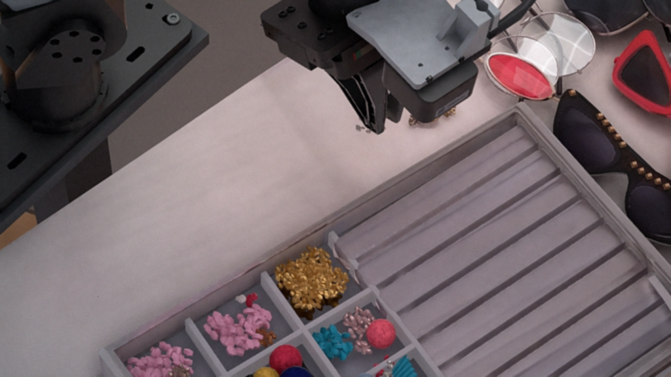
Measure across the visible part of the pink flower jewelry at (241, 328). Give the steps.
Actual size ≈ 3.6 cm
Edges: (221, 342), (268, 311)
Size in the image = √((268 - 221)² + (342 - 311)²) = 56 px
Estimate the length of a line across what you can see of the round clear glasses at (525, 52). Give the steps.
Actual size ≈ 4.6 cm
Edges: (499, 39), (559, 69)
Size in the image = √((559 - 499)² + (69 - 39)²) = 67 px
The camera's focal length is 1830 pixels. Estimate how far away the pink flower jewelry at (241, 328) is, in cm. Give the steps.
Distance = focal length · actual size / size in the image = 1830 · 3.6 / 56 = 117.6 cm
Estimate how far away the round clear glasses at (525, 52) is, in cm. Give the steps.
Distance = focal length · actual size / size in the image = 1830 · 4.6 / 67 = 125.6 cm
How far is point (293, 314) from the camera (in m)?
1.122
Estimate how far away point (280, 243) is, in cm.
113.7
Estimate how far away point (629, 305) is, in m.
1.132
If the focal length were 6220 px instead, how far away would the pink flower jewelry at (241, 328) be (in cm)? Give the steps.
Distance = focal length · actual size / size in the image = 6220 · 3.6 / 56 = 399.9 cm
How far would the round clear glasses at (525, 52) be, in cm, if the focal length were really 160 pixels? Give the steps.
Distance = focal length · actual size / size in the image = 160 · 4.6 / 67 = 11.0 cm
